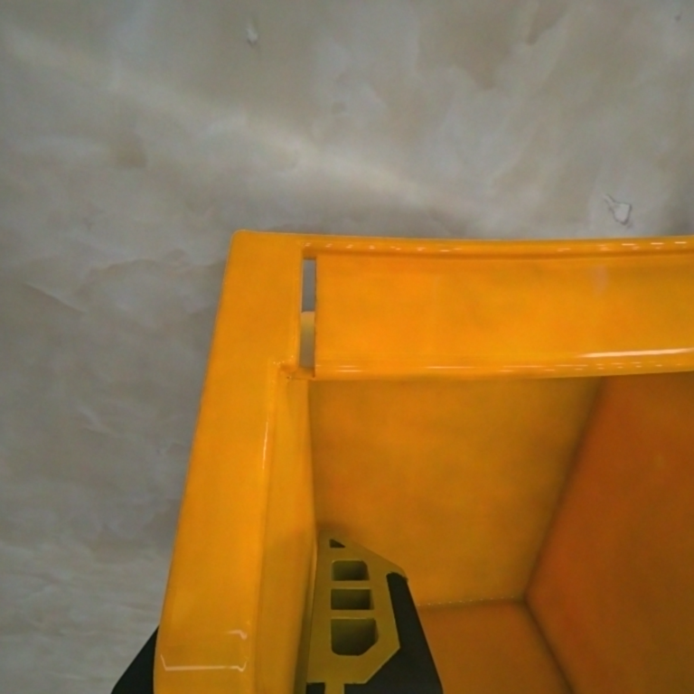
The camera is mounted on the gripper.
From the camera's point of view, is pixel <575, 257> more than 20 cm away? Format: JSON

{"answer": false}

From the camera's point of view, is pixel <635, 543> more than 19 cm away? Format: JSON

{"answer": false}

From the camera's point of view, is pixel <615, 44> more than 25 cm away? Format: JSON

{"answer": false}

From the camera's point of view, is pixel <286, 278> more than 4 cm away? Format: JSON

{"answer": true}

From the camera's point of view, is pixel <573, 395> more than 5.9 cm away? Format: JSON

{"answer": true}

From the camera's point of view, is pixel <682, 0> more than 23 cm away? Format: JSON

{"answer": false}

